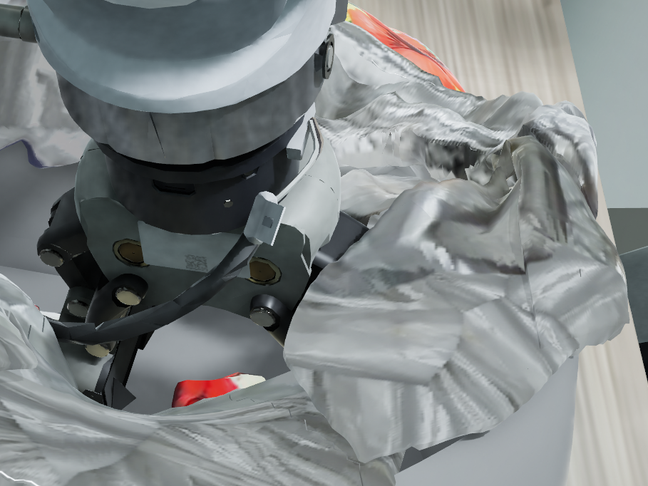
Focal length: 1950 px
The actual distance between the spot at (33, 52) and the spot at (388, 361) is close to 0.230 m.
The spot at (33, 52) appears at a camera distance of 0.696 m.
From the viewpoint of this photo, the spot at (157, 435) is 0.487 m away.
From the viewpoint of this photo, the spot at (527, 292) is 0.574 m away.
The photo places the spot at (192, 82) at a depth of 0.493 m.
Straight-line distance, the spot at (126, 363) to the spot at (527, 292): 0.147 m.
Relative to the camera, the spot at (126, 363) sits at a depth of 0.647 m.
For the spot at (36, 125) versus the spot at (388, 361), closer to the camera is the spot at (388, 361).
